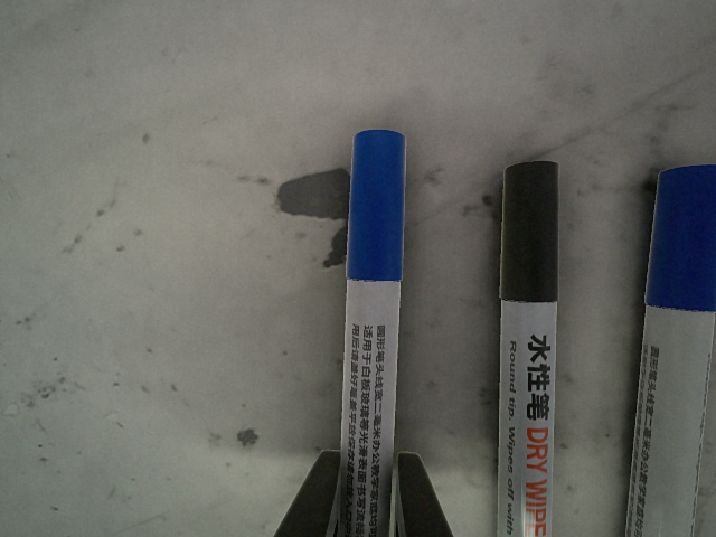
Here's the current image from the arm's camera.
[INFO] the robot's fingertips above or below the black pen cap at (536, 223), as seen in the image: below
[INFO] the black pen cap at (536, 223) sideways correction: 4 cm to the right
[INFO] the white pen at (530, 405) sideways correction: 4 cm to the right
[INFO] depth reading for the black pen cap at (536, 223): 9 cm
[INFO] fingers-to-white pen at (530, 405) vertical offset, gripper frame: 2 cm up
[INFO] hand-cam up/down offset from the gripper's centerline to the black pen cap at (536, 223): 6 cm up
